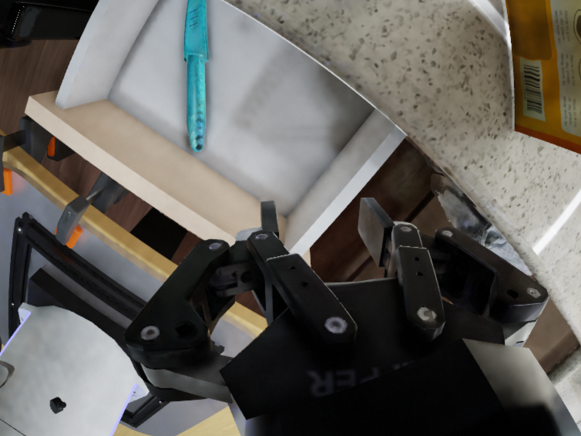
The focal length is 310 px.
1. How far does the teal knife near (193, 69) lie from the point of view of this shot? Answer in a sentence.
The teal knife near (193, 69) lies at roughly 261 millimetres from the camera.
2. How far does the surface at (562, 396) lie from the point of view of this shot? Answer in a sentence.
The surface at (562, 396) lies at roughly 360 millimetres from the camera.
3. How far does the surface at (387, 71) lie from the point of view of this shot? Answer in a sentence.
The surface at (387, 71) lies at roughly 157 millimetres from the camera.
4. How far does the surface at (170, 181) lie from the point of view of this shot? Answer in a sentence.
The surface at (170, 181) lies at roughly 250 millimetres from the camera.
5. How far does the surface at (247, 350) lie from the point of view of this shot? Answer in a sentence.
The surface at (247, 350) lies at roughly 76 millimetres from the camera.
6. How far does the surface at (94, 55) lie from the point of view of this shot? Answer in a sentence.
The surface at (94, 55) lies at roughly 209 millimetres from the camera.
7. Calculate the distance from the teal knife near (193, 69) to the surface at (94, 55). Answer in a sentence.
Measured point to point, the teal knife near (193, 69) and the surface at (94, 55) are 96 millimetres apart.
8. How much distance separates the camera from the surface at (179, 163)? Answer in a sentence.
In camera coordinates, the surface at (179, 163) has a depth of 284 millimetres.
